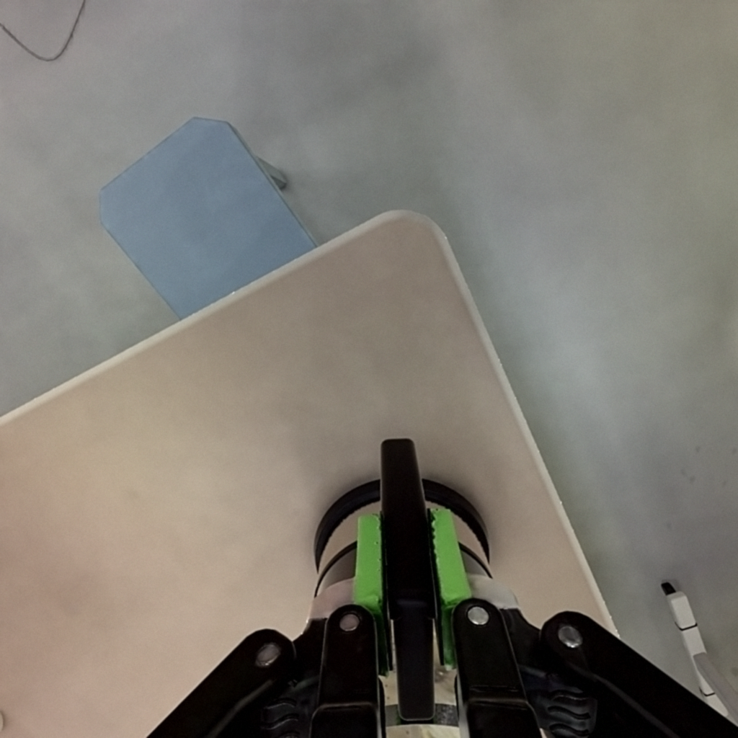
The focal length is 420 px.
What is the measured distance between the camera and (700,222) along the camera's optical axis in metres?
1.036

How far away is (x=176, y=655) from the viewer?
287 millimetres

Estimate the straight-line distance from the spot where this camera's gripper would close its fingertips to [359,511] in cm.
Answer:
8.9

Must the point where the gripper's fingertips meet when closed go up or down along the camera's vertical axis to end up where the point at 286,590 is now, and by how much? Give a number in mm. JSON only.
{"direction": "down", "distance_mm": 83}

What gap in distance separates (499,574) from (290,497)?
13.7 cm

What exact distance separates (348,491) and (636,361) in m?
1.159

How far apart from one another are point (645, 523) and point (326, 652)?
59.77 inches

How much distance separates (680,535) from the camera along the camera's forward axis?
1290 millimetres

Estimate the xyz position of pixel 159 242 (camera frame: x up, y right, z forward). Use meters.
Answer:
(0.198, -0.328, 0.661)

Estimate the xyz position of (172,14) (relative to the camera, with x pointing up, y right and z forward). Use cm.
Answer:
(79.1, -43.8, 94.1)

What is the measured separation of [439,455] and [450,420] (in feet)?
0.071

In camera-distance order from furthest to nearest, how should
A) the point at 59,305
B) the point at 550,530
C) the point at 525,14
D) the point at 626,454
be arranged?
the point at 626,454
the point at 59,305
the point at 525,14
the point at 550,530

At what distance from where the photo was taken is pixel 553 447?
1.218 metres

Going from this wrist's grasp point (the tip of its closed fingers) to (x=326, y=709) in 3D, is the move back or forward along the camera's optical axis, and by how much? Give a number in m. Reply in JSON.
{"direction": "back", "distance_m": 0.066}

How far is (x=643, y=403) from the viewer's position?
3.847ft

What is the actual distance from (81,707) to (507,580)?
1.034ft

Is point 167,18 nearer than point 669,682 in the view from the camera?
No

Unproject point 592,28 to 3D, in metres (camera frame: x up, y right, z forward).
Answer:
(0.749, 0.492, 0.928)

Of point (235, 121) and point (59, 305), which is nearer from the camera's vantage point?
point (235, 121)

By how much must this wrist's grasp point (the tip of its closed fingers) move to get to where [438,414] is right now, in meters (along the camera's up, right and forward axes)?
(0.033, 0.026, 0.089)

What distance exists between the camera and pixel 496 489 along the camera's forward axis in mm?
244

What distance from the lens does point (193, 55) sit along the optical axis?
37.88 inches

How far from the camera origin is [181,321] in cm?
22.1

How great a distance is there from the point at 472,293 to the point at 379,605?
1061mm

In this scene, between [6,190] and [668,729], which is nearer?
[668,729]

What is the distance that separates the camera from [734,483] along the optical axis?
1236mm

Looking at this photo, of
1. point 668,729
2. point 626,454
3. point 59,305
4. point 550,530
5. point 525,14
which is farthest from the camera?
point 626,454
